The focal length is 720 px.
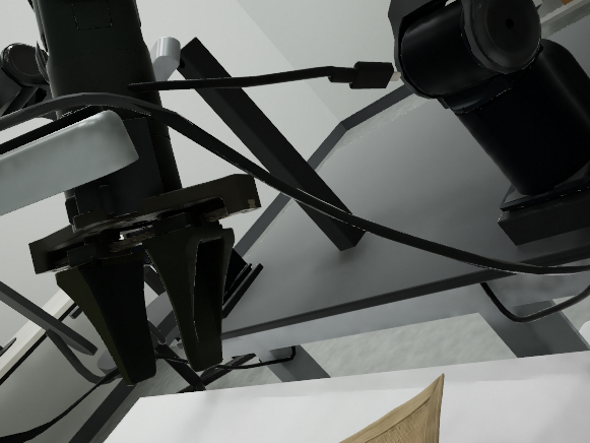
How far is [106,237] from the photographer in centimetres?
39.9

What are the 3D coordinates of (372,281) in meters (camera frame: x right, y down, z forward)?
(0.078, 0.061, 0.725)

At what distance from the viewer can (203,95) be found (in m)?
0.802

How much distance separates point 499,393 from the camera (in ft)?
1.886

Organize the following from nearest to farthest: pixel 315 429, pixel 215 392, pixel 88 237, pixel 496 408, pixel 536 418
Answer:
pixel 88 237, pixel 536 418, pixel 496 408, pixel 315 429, pixel 215 392

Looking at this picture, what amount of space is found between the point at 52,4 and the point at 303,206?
0.496m

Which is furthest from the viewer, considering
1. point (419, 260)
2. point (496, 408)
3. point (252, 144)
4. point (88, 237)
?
point (252, 144)

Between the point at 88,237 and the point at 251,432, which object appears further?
the point at 251,432

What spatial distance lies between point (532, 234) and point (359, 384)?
0.273 metres

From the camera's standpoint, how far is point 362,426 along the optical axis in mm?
681

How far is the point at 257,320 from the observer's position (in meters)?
0.885

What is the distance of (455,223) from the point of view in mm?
693

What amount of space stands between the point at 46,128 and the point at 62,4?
9.6 cm

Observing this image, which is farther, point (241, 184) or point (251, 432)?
point (251, 432)

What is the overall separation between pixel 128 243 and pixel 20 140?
96mm

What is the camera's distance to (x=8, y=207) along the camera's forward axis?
1.061ft

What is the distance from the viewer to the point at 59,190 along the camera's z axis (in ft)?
1.028

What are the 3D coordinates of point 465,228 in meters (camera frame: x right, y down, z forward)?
(0.158, 0.006, 0.668)

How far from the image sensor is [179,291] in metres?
0.363

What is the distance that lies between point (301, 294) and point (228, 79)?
496 mm

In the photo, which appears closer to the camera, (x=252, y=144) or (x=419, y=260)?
(x=419, y=260)

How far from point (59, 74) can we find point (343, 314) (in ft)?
1.521

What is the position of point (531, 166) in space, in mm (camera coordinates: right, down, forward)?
(171, -40, 521)
